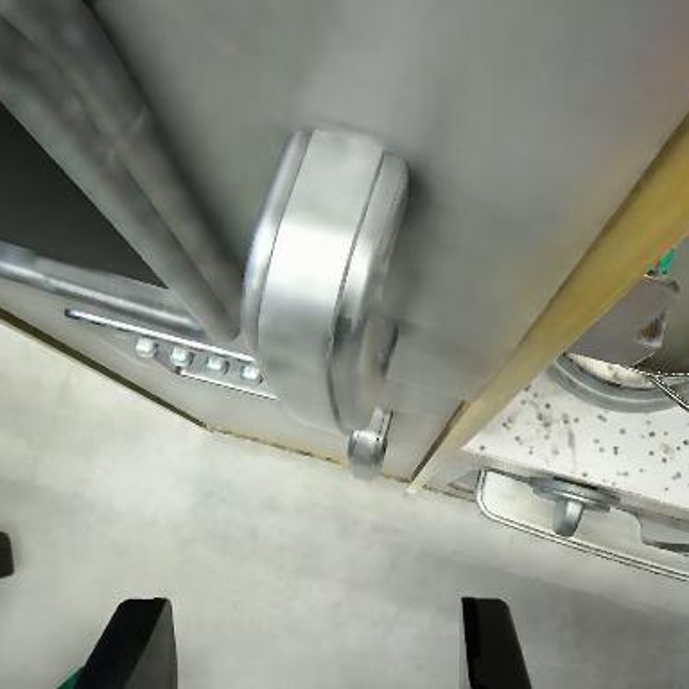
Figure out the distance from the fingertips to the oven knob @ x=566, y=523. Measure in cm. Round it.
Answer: 40
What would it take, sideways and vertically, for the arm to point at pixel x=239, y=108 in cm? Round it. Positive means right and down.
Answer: -1, -8
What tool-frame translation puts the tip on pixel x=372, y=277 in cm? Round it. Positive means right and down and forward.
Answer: +1, -5, +1
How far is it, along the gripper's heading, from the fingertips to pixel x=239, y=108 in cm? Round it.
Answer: 2
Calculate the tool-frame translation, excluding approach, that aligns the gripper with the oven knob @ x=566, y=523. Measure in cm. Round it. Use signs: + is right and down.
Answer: +12, +16
